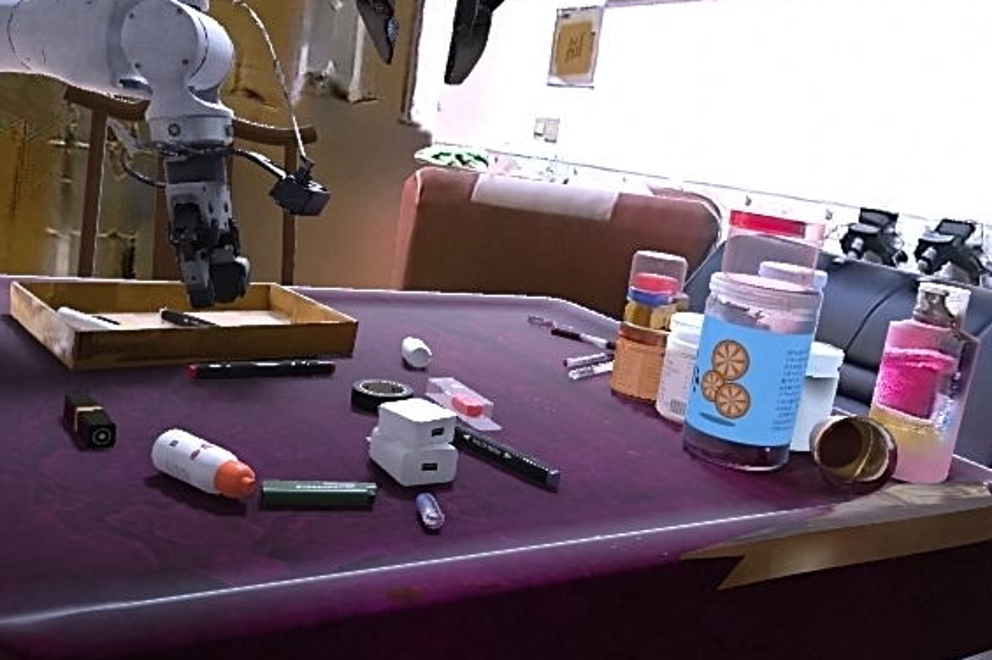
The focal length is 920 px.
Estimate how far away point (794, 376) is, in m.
0.852
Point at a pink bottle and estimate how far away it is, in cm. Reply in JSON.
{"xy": [929, 365], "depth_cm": 87.8}
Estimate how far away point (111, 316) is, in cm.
105.3
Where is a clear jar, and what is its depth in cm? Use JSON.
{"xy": [738, 394], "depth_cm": 84.8}
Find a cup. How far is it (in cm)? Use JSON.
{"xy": [855, 460], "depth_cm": 90.3}
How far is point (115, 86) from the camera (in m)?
0.907
